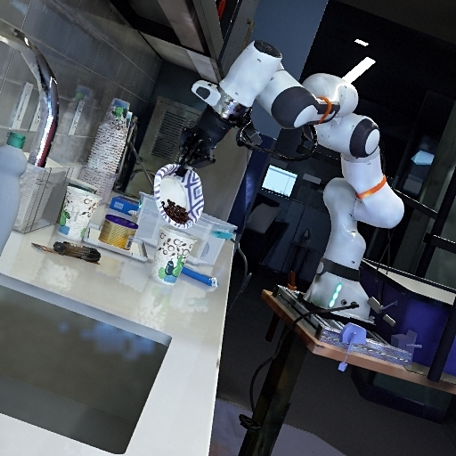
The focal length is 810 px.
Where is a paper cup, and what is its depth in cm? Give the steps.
Pixel: (167, 272)
Endpoints: (155, 252), (185, 262)
Size in the image = √((185 − 155)² + (262 − 252)²) = 32 px
Actual size ≈ 7.1 cm
Distance = focal length × actual size / size in the image = 810 × 7.1 / 32 = 179.7 cm
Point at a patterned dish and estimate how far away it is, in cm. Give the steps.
Pixel: (186, 191)
Endpoints: (179, 164), (179, 227)
Size in the image = 227 − 164 = 63 px
Actual size ≈ 14.7 cm
Distance = focal length × actual size / size in the image = 810 × 14.7 / 63 = 189.0 cm
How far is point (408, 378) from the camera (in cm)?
222.2
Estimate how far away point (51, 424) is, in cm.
126.5
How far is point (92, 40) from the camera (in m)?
2.35
